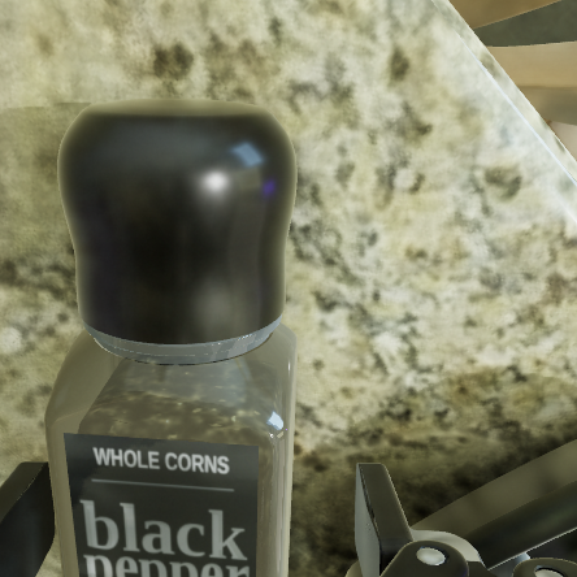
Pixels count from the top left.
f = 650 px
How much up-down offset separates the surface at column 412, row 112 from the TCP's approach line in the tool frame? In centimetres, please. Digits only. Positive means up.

+9.1

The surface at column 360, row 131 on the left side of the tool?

Nope

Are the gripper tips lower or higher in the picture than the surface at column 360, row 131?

Lower

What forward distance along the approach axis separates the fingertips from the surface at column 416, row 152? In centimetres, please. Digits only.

0.8

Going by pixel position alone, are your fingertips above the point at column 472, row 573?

Yep

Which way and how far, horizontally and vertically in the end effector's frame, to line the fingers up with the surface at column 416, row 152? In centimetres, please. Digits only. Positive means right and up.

+5.1, +8.2

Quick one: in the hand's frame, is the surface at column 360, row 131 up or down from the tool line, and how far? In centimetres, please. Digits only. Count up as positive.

+8.7

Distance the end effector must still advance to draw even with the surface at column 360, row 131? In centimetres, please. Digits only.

0.9

